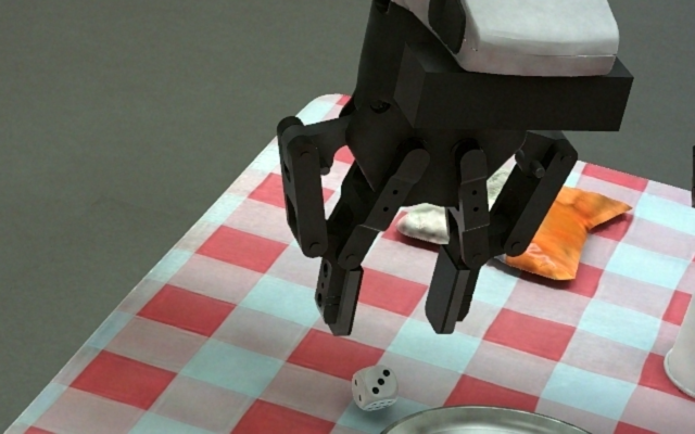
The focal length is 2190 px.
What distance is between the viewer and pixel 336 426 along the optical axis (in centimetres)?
104.2

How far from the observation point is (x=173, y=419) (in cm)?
102.4

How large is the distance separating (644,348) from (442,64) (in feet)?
1.165

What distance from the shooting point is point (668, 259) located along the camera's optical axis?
1265 millimetres

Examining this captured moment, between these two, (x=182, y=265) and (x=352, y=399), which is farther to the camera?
(x=182, y=265)

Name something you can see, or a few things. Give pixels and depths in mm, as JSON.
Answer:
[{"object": "white die", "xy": [379, 391], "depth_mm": 1047}]

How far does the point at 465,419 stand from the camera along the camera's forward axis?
1.046 meters

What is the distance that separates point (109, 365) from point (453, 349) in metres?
0.183

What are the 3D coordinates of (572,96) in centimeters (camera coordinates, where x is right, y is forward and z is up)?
(9.0, 87.4, 4.8)

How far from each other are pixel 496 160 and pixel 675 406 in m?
0.218

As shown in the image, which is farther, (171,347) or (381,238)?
(381,238)

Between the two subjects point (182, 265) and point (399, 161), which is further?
point (182, 265)

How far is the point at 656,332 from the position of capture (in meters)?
1.182

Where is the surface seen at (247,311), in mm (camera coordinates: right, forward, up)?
(-52, 1128, -49)

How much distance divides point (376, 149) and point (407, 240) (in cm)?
29.4

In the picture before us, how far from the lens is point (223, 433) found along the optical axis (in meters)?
1.021

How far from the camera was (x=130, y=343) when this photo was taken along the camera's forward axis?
1080mm

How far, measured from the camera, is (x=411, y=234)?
1223 mm
